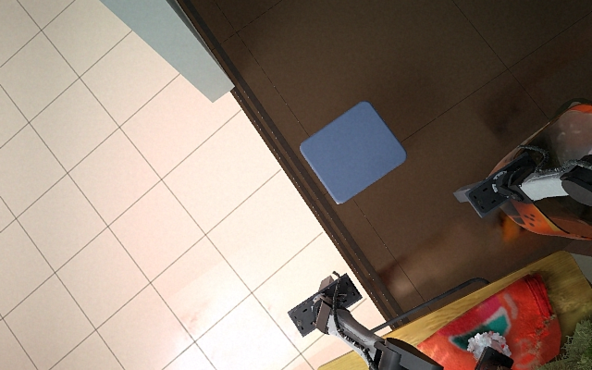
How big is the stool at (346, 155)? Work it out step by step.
Actual span ~ 29.8 cm
Endpoints: (317, 176), (388, 127)
Apparent span = sqrt((388 - 317)**2 + (176 - 127)**2) = 86 px
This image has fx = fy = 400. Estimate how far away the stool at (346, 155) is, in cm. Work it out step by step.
Depth = focal length * actual span / apparent span = 400 * 29.8 / 86 = 138.6 cm
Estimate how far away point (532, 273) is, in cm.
111.6
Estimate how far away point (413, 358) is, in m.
0.753
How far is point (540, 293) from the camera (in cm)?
108.6
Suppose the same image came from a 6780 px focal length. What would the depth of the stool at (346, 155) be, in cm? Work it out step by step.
Depth = focal length * actual span / apparent span = 6780 * 29.8 / 86 = 2349.3 cm
